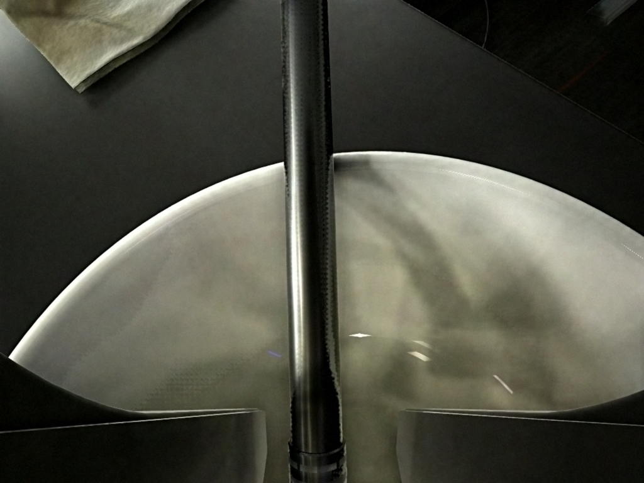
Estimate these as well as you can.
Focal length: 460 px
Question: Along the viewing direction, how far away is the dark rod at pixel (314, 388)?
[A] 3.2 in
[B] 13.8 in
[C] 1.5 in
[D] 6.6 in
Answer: A

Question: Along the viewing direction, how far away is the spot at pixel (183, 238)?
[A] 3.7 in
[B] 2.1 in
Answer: A

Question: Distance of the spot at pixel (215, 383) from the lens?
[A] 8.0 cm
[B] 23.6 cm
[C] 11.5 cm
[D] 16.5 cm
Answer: C

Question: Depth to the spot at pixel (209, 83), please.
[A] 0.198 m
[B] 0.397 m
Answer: A

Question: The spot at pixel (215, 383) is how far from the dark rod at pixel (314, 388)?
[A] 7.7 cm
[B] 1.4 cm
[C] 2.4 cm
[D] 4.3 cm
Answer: D

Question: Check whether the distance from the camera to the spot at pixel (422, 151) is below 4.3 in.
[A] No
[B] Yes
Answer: A

